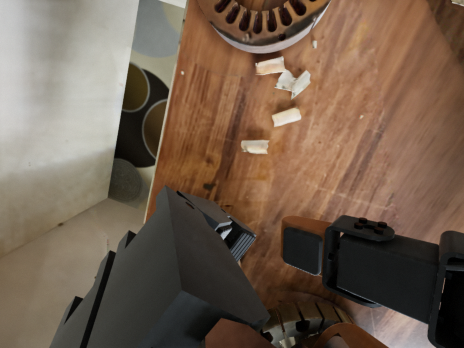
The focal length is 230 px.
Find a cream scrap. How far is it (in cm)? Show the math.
Pixel: (260, 68)
Opposite edges: (255, 69), (284, 63)
Span in pixels = √((284 - 255)² + (69 - 63)²) = 30 px
Physical span ≈ 2.1 cm
Depth = focal length × physical span / span in pixels = 230 × 2.1 / 30 = 16.1 cm
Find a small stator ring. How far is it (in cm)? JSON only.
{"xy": [300, 12], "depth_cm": 14.8}
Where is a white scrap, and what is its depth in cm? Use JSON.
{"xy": [298, 87], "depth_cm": 16.5}
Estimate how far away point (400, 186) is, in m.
0.175
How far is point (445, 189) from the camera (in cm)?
17.0
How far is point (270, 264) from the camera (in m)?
0.215
